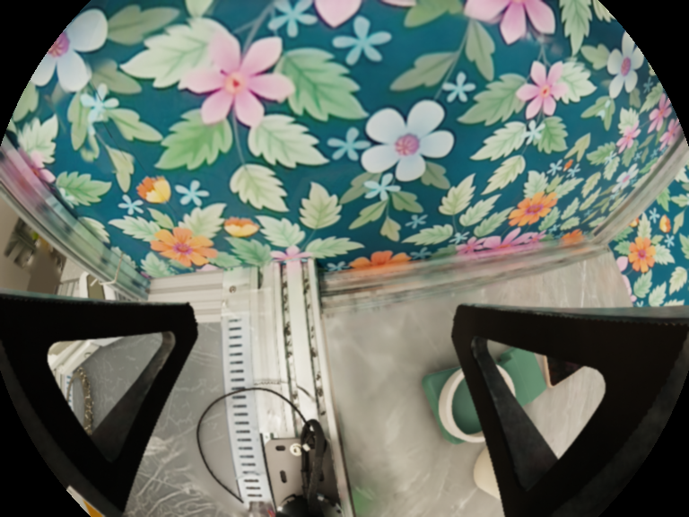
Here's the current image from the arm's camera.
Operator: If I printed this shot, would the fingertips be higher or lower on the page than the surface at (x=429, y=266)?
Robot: The fingertips are lower in the shot.
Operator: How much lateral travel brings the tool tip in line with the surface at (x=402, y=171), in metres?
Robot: 0.06 metres right or so.
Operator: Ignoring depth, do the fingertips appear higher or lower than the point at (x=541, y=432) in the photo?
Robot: The fingertips are higher in the photo.
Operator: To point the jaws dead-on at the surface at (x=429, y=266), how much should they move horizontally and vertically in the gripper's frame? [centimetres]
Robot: Aligning the claw with the surface at (x=429, y=266) in the gripper frame takes 14 centimetres right and 5 centimetres down.
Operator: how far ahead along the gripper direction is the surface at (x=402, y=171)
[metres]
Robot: About 0.17 metres, forward only.
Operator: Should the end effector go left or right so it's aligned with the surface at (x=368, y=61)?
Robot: Right for the surface at (x=368, y=61).
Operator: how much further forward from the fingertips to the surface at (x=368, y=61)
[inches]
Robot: About 3 inches along the axis.
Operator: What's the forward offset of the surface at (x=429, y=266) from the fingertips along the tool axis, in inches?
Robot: Something like 11 inches.
